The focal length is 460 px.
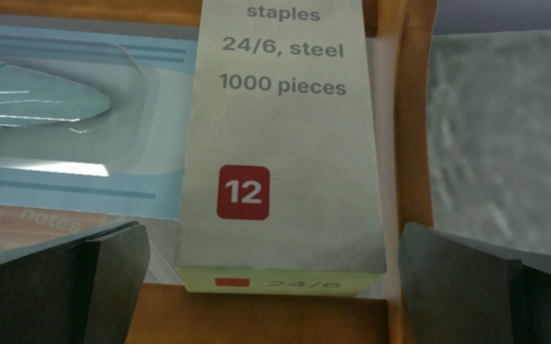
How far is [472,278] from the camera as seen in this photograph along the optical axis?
7.4 cm

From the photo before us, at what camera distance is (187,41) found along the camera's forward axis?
0.593ft

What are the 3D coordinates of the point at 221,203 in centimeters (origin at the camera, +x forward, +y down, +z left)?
(11.6, 0.8, 1.4)

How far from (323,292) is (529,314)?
0.076 meters

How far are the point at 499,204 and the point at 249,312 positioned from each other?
251 mm

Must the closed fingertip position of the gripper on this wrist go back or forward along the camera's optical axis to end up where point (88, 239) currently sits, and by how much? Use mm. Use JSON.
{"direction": "back", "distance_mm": 24}

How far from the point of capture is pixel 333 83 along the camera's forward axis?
0.135 meters

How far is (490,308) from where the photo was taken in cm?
6.9

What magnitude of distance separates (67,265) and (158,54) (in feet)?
0.391

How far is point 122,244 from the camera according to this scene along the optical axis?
0.094 metres

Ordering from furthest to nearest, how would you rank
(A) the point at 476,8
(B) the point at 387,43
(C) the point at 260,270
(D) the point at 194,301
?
(A) the point at 476,8
(B) the point at 387,43
(D) the point at 194,301
(C) the point at 260,270

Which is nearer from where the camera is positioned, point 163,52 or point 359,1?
point 359,1

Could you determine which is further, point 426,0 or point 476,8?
point 476,8

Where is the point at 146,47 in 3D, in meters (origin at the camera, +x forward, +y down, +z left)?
(0.179, -0.049, 0.051)

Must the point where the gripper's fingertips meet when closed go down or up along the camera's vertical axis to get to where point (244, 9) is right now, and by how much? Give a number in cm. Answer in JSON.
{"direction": "up", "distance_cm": 6.2}

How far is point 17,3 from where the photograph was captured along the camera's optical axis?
0.600 feet

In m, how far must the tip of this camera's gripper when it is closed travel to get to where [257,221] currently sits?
0.008

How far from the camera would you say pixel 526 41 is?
38.5 cm

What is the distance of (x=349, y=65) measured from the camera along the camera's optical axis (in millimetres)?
139

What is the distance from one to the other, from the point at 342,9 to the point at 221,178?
72mm

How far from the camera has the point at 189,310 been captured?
137 millimetres

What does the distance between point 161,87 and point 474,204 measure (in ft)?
0.802

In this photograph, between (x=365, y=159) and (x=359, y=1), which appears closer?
(x=365, y=159)

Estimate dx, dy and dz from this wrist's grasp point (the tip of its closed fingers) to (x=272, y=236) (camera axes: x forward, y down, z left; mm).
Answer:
(5, 6, 1)

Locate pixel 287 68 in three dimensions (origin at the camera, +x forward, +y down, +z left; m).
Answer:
(0.136, -0.031, -0.004)

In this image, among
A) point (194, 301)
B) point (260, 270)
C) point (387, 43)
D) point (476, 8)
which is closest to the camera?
point (260, 270)

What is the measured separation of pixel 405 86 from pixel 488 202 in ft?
0.705
